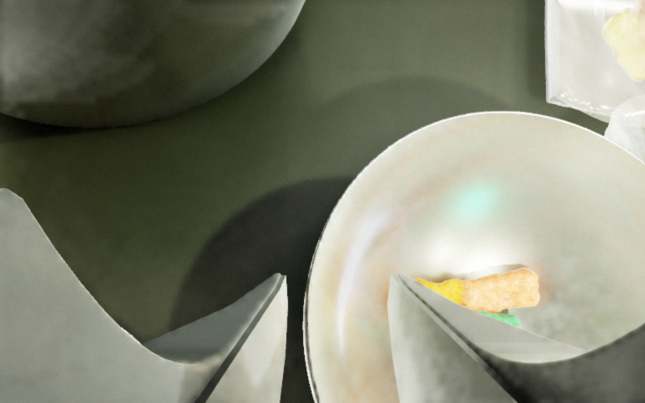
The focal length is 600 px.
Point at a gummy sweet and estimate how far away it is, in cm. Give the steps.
Pixel: (518, 293)
Edge pixels: (462, 299), (538, 285)
Span in pixels = √((538 - 462)² + (299 - 285)²) = 77 px
Actual span ≈ 2.6 cm
Distance from the camera = focal length · actual span / span in pixels = 600 · 2.6 / 77 = 20.3 cm
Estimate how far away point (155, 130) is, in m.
0.22
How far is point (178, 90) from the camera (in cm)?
19.8
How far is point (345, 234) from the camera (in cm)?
18.2
